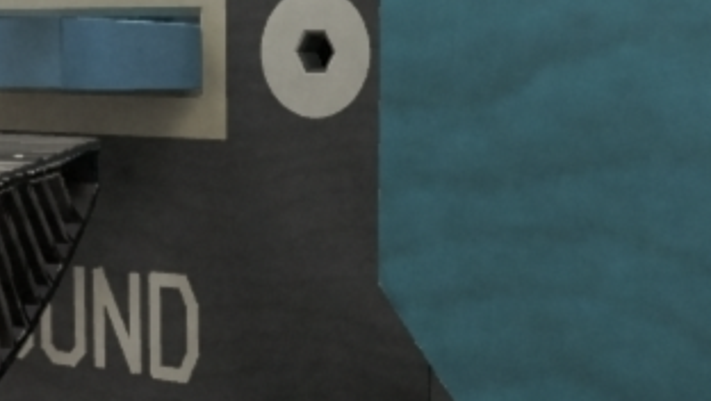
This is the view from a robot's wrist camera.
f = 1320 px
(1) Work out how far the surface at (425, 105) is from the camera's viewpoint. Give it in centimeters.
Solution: 10.9 cm
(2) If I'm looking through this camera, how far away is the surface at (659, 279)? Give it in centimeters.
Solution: 9.4 cm
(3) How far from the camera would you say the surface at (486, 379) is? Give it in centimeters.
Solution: 10.6 cm
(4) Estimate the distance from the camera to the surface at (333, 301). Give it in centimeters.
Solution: 20.7 cm
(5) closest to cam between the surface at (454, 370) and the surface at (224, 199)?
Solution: the surface at (454, 370)
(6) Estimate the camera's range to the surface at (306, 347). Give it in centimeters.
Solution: 21.0 cm
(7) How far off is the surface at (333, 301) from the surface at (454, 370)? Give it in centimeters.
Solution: 9.9 cm
